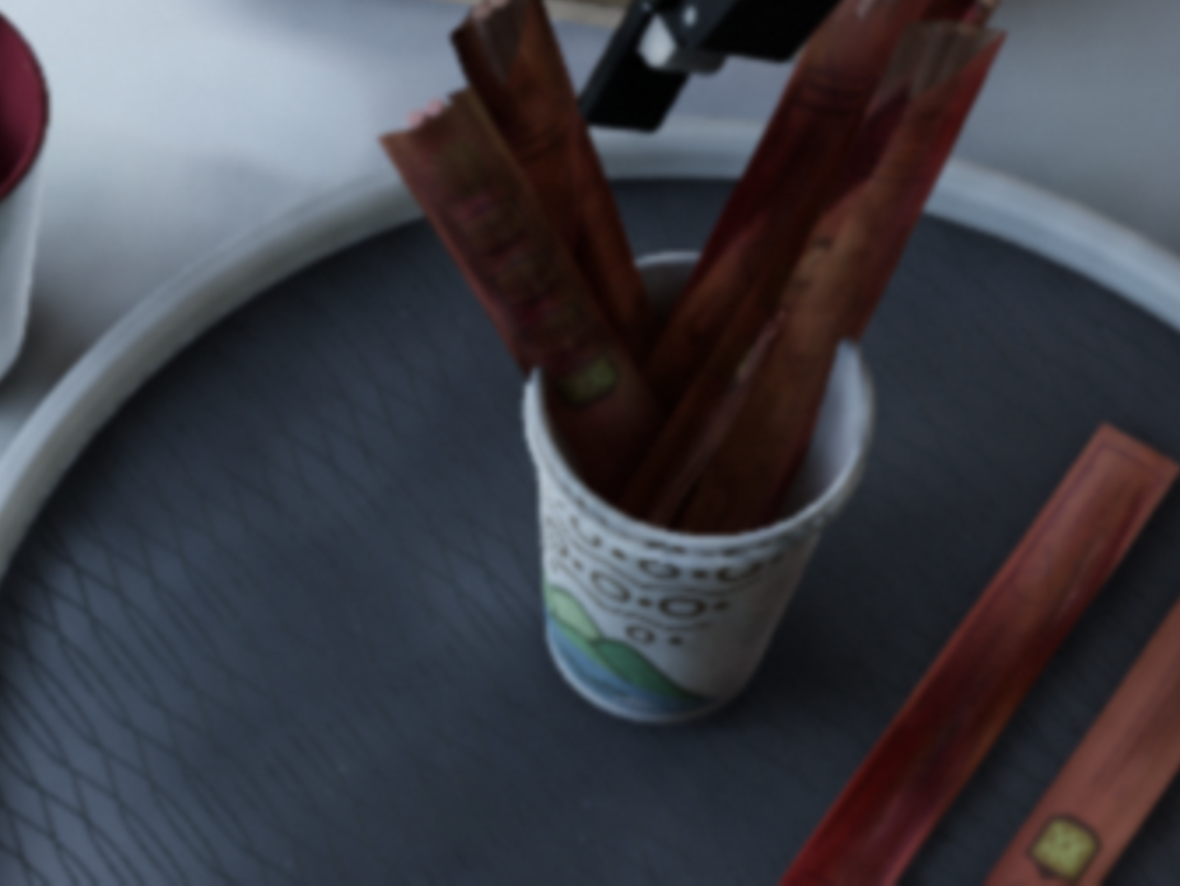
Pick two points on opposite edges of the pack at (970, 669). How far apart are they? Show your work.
Actual size ~ 2.6 cm
Edge pixels: (942, 649), (1019, 703)
Apparent size = sqrt((1019 - 942)**2 + (703 - 649)**2) = 94 px
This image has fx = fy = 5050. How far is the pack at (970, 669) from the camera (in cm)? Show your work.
Distance from the camera = focal length * actual size / apparent size = 5050 * 2.6 / 94 = 139.7 cm
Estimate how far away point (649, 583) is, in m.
1.284
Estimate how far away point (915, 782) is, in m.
1.356
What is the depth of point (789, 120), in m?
1.265
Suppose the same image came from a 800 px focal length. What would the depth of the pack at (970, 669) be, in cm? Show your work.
Distance from the camera = focal length * actual size / apparent size = 800 * 2.6 / 94 = 22.1 cm
